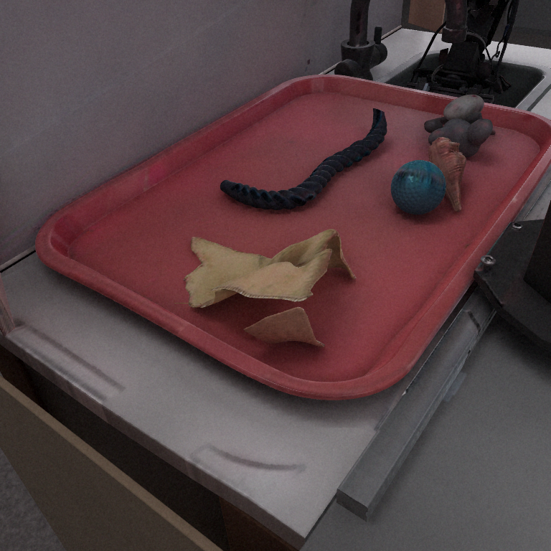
- Could you tell me how far apart the dark blue twisted cord at x=247, y=197 and the gray animal at x=462, y=129 really are?
- 20.3 centimetres
- Which one is closer up, the blue ball at x=426, y=187 or the gray animal at x=462, y=129?
- the blue ball
- Determine whether the dark blue twisted cord at x=247, y=197 or the spot at pixel x=382, y=469 is closer to the camera.
- the spot at pixel x=382, y=469
- Camera distance of the yellow cloth at x=232, y=272?
- 38.1 centimetres
- camera to the brown seashell at x=453, y=174 distance pls
- 43.6 centimetres
- I'd like to know which is nearer the camera: the spot at pixel x=538, y=72 or the spot at pixel x=130, y=341.
- the spot at pixel x=130, y=341
- Which has the larger distance to the camera, the spot at pixel x=259, y=134 or the spot at pixel x=198, y=507?
- the spot at pixel x=259, y=134
